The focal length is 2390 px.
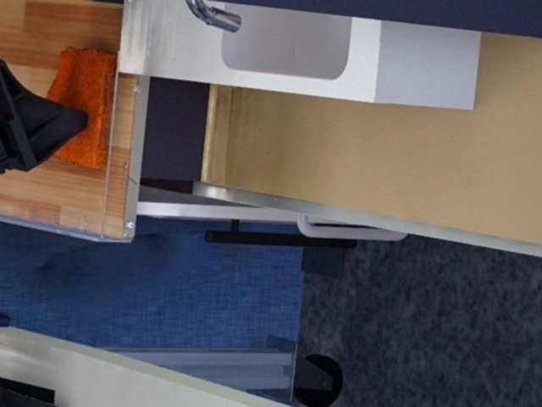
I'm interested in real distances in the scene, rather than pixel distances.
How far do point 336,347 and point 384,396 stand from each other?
0.330 feet

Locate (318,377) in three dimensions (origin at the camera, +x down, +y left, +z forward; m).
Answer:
(0.191, -0.053, 2.624)

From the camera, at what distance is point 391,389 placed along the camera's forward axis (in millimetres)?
2589

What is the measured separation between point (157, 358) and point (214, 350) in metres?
0.094

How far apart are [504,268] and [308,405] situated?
0.310 metres

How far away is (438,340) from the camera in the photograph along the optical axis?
2.531 meters

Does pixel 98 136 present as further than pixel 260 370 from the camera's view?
No

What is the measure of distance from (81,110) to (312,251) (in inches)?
26.02

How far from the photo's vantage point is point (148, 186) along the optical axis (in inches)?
90.94

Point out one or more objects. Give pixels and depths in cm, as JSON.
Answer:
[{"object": "folded orange towel", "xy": [88, 86], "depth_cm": 209.5}]

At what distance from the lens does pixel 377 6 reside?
1611mm

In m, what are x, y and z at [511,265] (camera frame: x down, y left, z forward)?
(0.064, -0.247, 2.443)

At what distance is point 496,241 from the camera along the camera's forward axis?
5.896 feet

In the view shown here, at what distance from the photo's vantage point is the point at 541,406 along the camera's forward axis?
2.399 metres

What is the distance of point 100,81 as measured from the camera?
2.079 metres

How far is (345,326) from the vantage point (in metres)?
2.659

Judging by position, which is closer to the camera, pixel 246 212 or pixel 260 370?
pixel 246 212

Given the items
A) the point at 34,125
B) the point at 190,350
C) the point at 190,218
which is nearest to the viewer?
the point at 34,125
